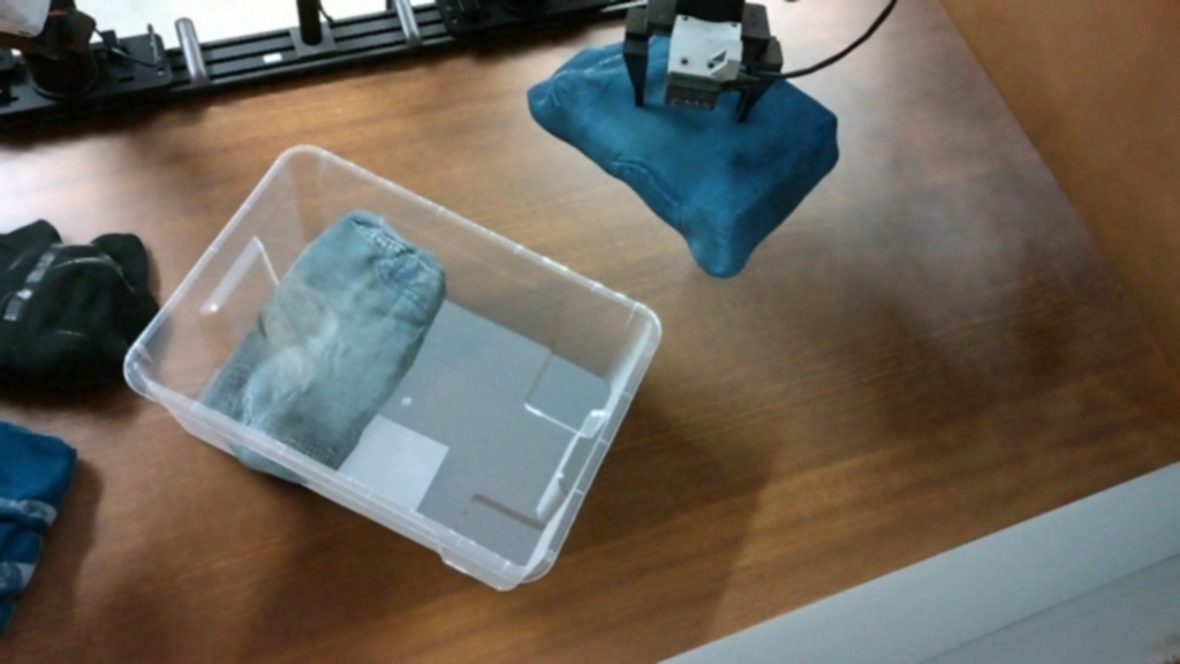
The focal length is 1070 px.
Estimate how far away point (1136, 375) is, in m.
1.19
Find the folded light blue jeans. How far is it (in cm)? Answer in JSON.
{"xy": [267, 384], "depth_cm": 94.9}
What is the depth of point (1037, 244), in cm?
124.5
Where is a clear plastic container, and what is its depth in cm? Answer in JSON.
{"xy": [541, 410], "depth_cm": 105.3}
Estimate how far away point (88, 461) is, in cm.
96.2
